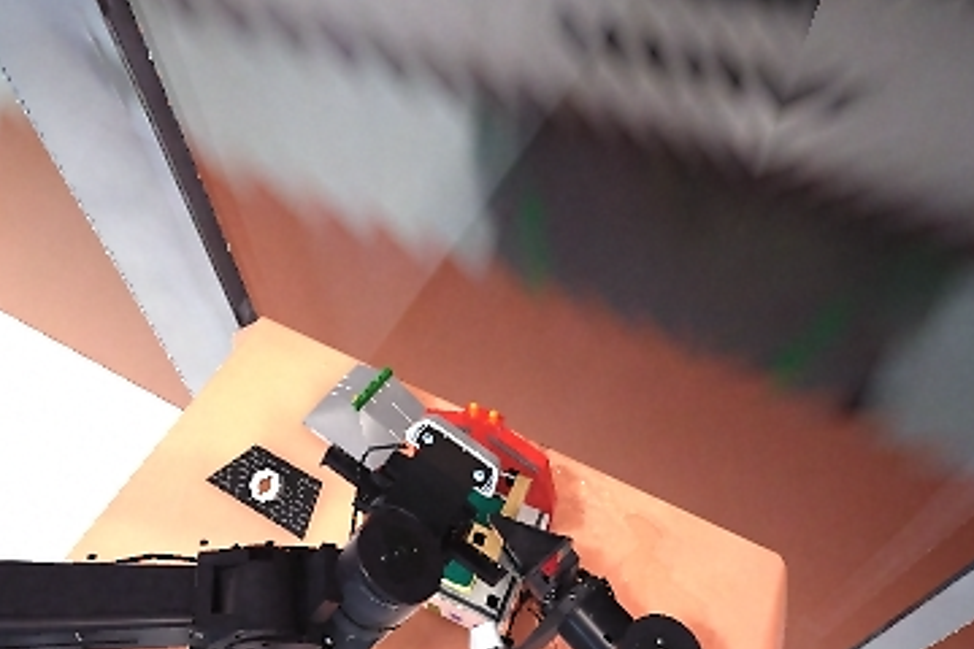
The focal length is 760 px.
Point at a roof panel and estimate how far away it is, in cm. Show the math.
Location: (282, 504)
Endpoints: (254, 510), (285, 459)
Apparent span = sqrt((285 - 254)^2 + (510 - 459)^2) = 60 px
Real span ≈ 7.0 cm
Distance = focal length * real span / apparent span = 760 * 7.0 / 60 = 88.7 cm
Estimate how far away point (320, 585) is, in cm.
48.8
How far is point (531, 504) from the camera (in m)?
0.809
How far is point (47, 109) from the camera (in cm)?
96.2
